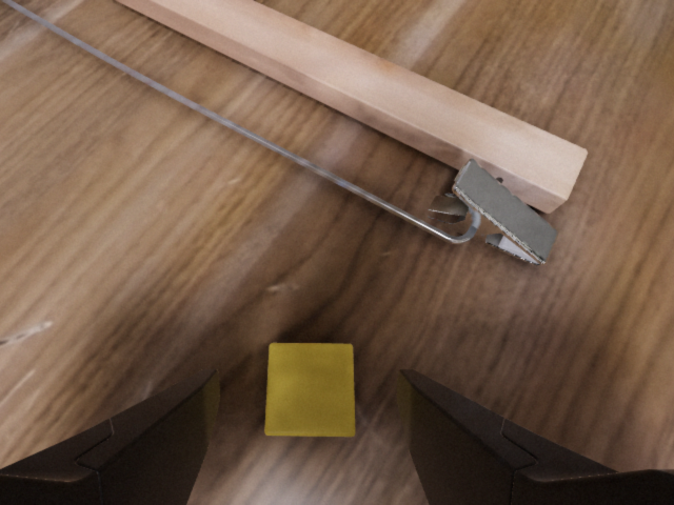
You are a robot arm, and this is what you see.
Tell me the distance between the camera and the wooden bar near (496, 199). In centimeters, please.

14.0

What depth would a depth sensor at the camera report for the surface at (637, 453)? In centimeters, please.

13.0

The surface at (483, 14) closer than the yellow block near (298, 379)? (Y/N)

N

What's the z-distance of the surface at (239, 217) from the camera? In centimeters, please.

15.2

